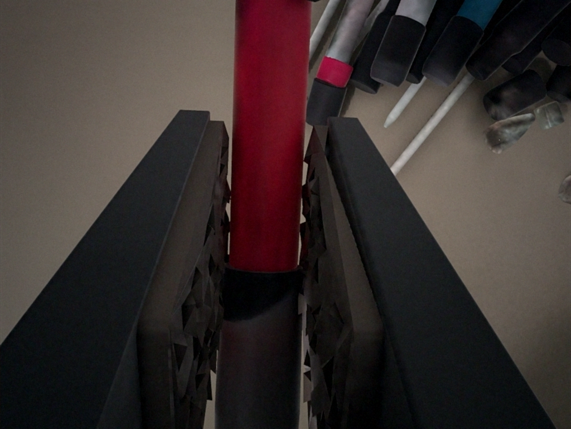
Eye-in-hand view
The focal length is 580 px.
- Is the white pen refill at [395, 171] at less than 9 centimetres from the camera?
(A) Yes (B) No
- (B)
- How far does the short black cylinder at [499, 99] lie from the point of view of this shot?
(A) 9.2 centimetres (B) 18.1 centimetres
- (B)
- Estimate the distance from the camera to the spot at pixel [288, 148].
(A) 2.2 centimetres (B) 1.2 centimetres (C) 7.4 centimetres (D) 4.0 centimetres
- (C)
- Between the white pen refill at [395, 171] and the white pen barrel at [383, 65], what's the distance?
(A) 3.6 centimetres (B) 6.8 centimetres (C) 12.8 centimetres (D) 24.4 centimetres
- (A)
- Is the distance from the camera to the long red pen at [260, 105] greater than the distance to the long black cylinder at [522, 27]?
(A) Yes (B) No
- (B)
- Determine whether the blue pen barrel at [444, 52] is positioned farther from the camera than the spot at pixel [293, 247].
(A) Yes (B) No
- (A)
